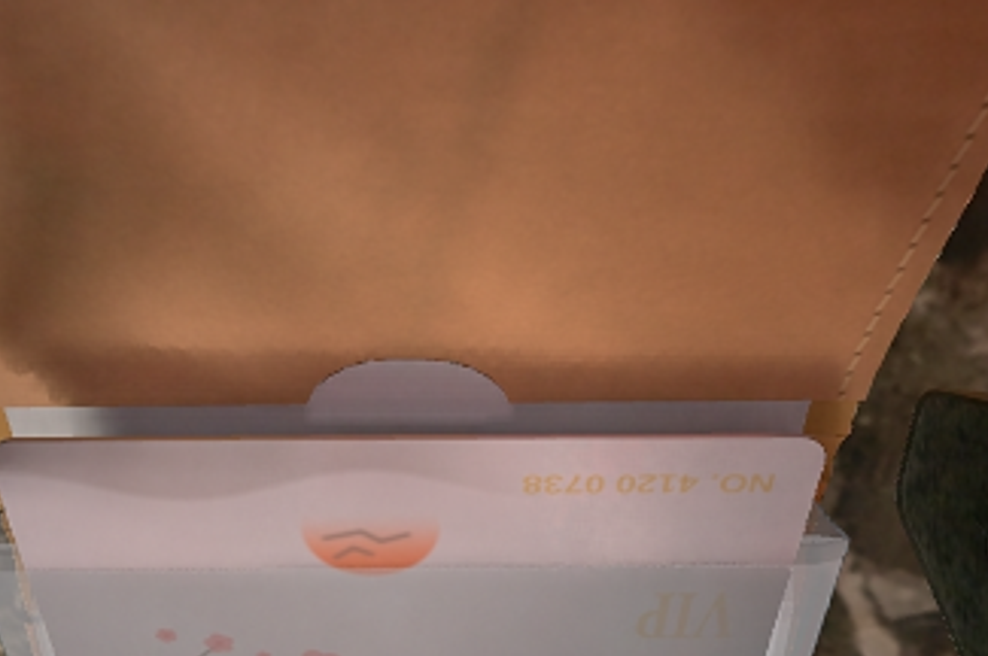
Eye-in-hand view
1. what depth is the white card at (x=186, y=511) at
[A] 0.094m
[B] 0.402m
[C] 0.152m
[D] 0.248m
[A]
